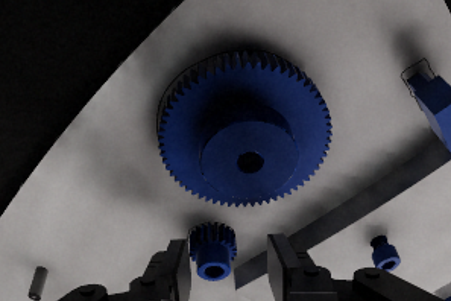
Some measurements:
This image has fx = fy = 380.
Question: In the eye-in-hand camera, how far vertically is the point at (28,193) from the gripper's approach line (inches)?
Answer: It's 1.1in up.

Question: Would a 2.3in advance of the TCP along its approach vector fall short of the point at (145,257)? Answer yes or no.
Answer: no

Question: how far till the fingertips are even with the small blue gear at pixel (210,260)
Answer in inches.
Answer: 0.3in ahead.

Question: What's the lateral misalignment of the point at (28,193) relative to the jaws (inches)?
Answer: Roughly 3.6in left.

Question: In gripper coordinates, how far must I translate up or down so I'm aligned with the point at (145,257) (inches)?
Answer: The gripper should go 0.5in down.

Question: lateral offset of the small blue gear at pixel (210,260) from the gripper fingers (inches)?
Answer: From here, 0.3in left.

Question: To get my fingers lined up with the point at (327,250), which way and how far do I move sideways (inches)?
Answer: Close to 1.8in right.

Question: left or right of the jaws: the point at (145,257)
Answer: My answer: left.

